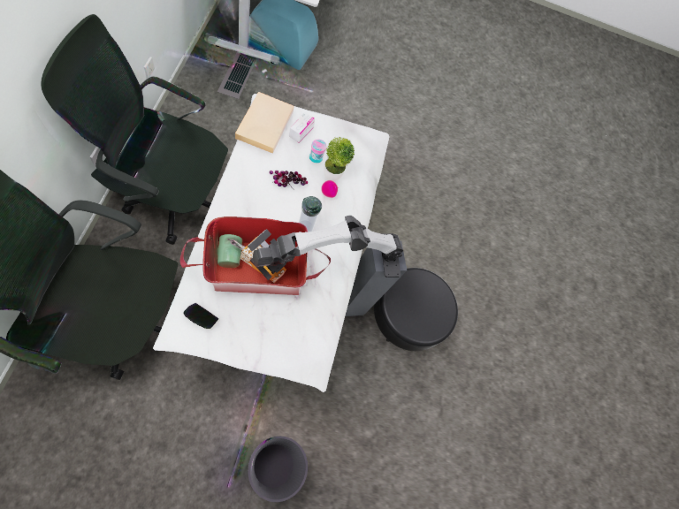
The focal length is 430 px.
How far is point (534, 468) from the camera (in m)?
2.359
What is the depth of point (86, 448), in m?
1.970
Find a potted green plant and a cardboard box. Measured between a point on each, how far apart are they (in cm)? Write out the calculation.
Potted green plant: at (336, 164), depth ≈ 182.6 cm
Cardboard box: at (261, 119), depth ≈ 196.1 cm
Offset across the image ≈ 41.2 cm
Depth offset = 196.1 - 182.6 = 13.5 cm
Straight-line distance = √(offset across the image² + depth offset²) = √(41.2² + 13.5²) = 43.4 cm
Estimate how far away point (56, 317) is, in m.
1.762
